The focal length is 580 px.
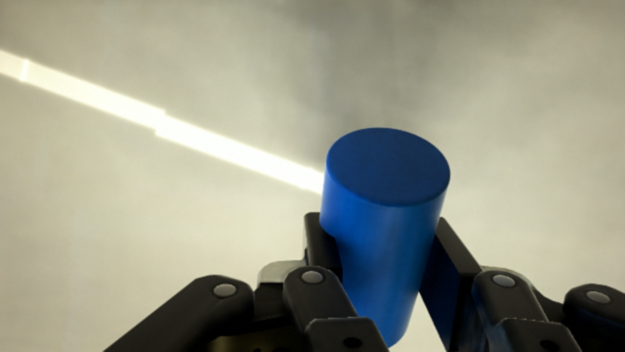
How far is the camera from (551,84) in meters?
0.189

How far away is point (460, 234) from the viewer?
0.225 meters

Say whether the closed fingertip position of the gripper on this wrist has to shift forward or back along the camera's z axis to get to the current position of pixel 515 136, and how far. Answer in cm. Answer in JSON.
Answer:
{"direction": "forward", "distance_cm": 3.0}

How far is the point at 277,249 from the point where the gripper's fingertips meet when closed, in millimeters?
64

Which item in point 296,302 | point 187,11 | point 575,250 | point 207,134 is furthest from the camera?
point 575,250

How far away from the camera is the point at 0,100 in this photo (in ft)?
0.599

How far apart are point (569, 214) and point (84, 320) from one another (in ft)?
0.661

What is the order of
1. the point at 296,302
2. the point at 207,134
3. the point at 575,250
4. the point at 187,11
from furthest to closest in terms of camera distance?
the point at 575,250, the point at 207,134, the point at 187,11, the point at 296,302

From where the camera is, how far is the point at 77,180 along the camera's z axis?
202mm

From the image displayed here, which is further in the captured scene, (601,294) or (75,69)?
(75,69)

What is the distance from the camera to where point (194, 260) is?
0.227 meters

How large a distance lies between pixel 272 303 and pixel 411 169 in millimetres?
48

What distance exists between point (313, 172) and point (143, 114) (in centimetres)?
6.1

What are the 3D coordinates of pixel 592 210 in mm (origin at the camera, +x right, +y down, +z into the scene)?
(107, 13, 222)

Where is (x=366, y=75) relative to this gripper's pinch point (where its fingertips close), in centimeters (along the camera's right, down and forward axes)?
(0.1, -5.2, 1.3)

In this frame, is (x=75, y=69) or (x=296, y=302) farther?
(x=75, y=69)

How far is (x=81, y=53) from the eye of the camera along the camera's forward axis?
175 millimetres

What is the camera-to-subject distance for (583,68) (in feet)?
0.610

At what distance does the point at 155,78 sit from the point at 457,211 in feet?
0.390

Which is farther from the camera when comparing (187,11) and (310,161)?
(310,161)

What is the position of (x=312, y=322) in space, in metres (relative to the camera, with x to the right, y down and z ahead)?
(0.000, 0.025, 0.099)

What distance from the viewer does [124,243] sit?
0.220 meters

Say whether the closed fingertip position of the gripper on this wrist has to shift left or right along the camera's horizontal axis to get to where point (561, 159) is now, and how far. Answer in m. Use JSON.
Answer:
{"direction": "right", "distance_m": 0.072}

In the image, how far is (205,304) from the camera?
11.0 centimetres

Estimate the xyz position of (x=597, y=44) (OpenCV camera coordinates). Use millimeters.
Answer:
(89, -41, 181)

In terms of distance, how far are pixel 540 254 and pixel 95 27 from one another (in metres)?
0.185

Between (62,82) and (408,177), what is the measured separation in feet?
0.369
